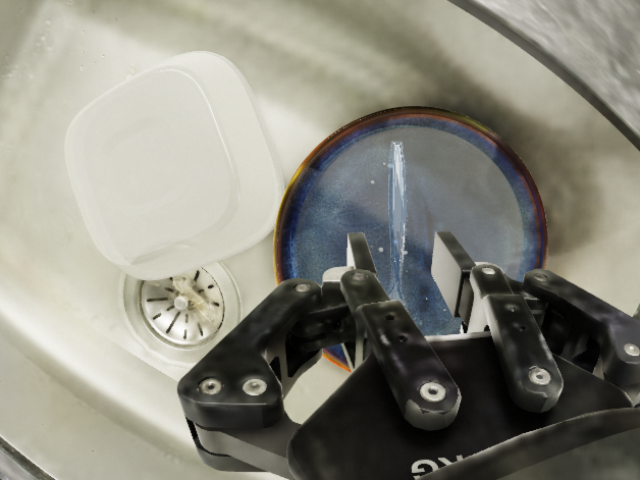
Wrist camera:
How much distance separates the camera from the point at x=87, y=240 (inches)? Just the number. 12.6
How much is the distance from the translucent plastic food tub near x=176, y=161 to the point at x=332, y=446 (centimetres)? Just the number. 23.3
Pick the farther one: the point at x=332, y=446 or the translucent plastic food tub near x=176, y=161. translucent plastic food tub near x=176, y=161
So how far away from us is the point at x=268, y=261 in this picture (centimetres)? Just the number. 32.0
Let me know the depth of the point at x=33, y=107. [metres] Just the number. 0.296
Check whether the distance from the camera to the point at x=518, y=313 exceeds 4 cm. yes
